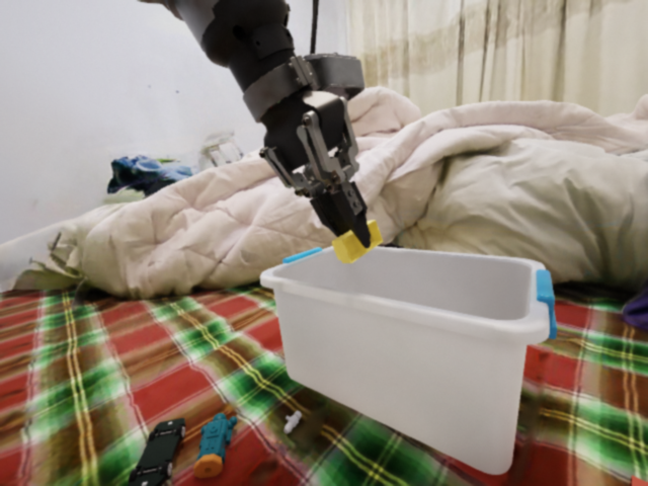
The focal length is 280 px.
From the camera's viewpoint, the farther of the point at (509, 398) and the teal toy at (207, 462) is the teal toy at (207, 462).
The white plastic bin at (390, 320) sits 22.4 cm from the camera.
Depth-wise, of the black toy car at (154, 475) and the point at (453, 260), the nearer is the black toy car at (154, 475).
The depth of the point at (425, 208) is 56.9 cm.
Comparing the point at (369, 98) with the point at (587, 169), the nearer to the camera is the point at (587, 169).
Between the point at (545, 317) and the point at (378, 259), the one lying at greater depth is the point at (378, 259).
